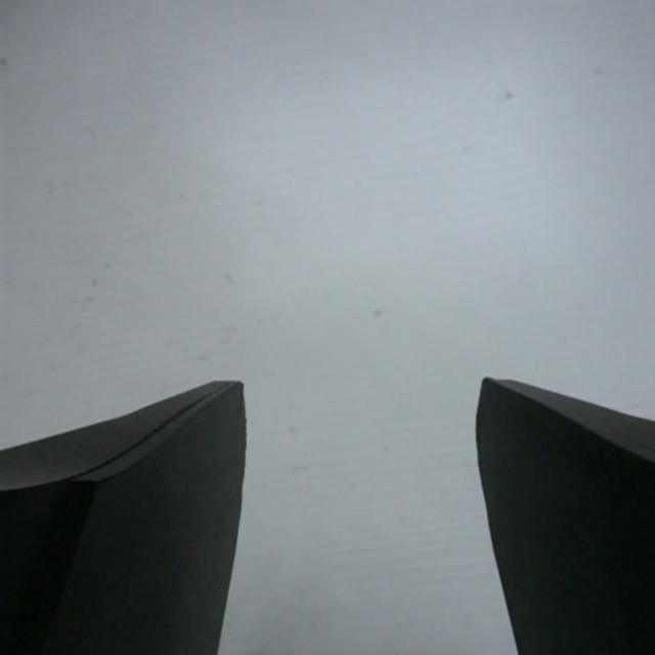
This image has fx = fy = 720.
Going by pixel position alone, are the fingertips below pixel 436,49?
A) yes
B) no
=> A
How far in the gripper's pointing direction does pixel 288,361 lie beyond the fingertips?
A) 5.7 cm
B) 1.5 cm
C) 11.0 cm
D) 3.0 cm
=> C
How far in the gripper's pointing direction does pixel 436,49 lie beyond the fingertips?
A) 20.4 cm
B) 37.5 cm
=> A
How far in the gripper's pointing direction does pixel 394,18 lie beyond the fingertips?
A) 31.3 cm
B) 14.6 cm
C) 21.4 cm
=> C
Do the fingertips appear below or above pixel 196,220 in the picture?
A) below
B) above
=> A
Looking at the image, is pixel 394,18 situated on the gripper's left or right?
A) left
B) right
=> B
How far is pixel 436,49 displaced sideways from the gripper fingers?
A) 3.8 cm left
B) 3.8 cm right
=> B
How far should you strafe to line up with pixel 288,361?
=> 2.0 cm left
